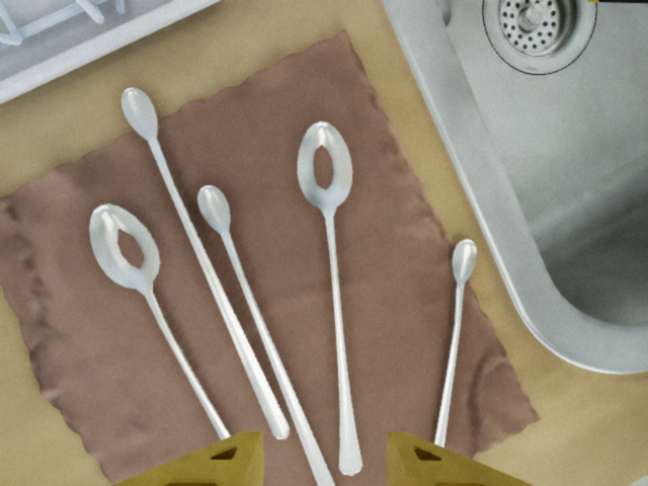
distance from the long spoon at (112, 222) to the white wire dish rack at (56, 18) is roughly 9 cm
The distance from the camera to point (199, 104) is 17 cm.
Checking the white wire dish rack at (56, 18) against point (594, 188), the farther from the camera turns out to be point (594, 188).
Point (269, 97) lies at roughly 17 cm from the camera.
The actual distance between point (199, 104) and point (594, 188) is close to 40 cm.
From where the picture was taken, the long spoon at (112, 222) is about 17 cm away.
